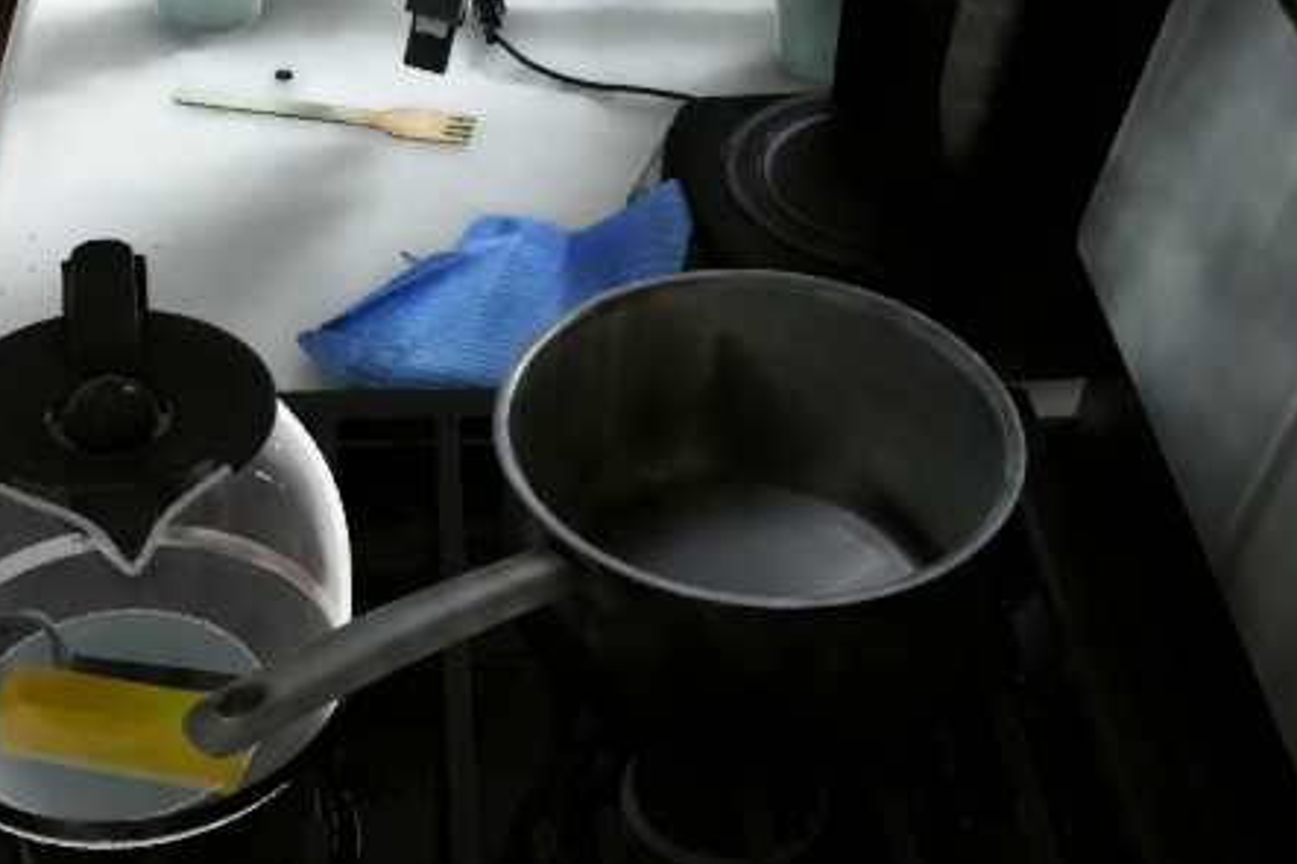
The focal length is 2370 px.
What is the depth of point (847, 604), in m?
0.783
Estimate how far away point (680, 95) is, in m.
1.278
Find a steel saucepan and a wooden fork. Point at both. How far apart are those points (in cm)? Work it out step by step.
Steel saucepan: pixel (733, 461), depth ≈ 97.5 cm
Wooden fork: pixel (405, 127), depth ≈ 124.1 cm
Gap across the image ≈ 23.7 cm
Depth gap = 124.1 - 97.5 = 26.6 cm
Total distance = sqrt(gap across the image^2 + depth gap^2) = sqrt(23.7^2 + 26.6^2) = 35.6 cm
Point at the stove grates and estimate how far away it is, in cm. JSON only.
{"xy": [1143, 824], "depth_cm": 85.1}
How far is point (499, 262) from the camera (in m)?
1.138
